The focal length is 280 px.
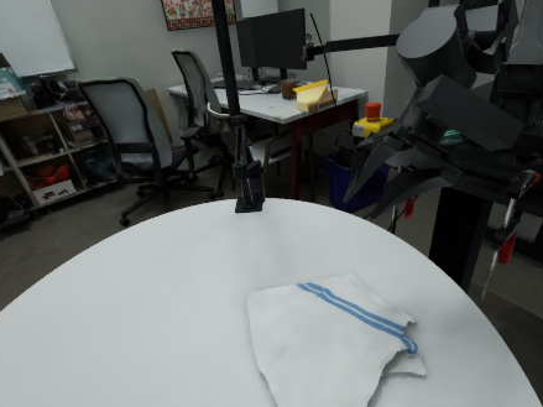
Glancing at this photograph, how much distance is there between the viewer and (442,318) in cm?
47.8

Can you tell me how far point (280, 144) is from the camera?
6.836 feet

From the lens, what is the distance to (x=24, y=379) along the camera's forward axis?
1.506ft

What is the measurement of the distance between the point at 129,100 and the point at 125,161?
0.446 meters

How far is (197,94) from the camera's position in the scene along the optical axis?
2006 mm

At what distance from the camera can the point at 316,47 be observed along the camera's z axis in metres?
0.811

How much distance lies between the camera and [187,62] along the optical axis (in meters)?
1.839

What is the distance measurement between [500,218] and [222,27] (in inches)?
69.23

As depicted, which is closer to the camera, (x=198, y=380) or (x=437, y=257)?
(x=198, y=380)

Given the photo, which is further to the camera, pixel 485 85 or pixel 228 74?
pixel 485 85

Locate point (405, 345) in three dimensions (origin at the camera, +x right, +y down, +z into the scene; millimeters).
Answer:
(192, 203, 429)

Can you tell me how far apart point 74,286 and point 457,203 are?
0.841 metres

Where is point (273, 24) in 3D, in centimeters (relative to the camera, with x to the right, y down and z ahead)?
(1.2, -121.4, 183.6)

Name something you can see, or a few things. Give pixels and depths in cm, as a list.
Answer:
- white cloth [339,358]: 42.4 cm
- desk chair [199,100]: 203.8 cm
- black clamp stand [231,85]: 62.8 cm

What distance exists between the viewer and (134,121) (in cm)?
174.8

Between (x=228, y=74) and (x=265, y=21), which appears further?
(x=265, y=21)

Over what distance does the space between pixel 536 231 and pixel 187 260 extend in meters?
1.742

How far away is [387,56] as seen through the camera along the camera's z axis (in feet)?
5.332
